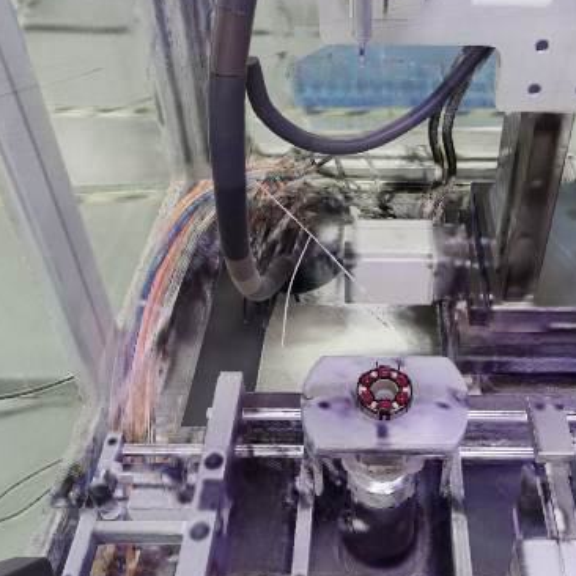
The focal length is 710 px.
the wound stator coil at column 372, row 384 depth estimate = 13.3 inches
the point at column 334, row 287 camera distance = 34.2 inches
farthest of the point at column 411, row 575 and the point at column 557, row 151 = the point at column 557, row 151
far object the point at column 257, row 203 vs the point at column 402, row 510 = the point at column 257, row 203
distance from the point at column 257, row 203 to the point at column 562, row 29 = 17.3 inches
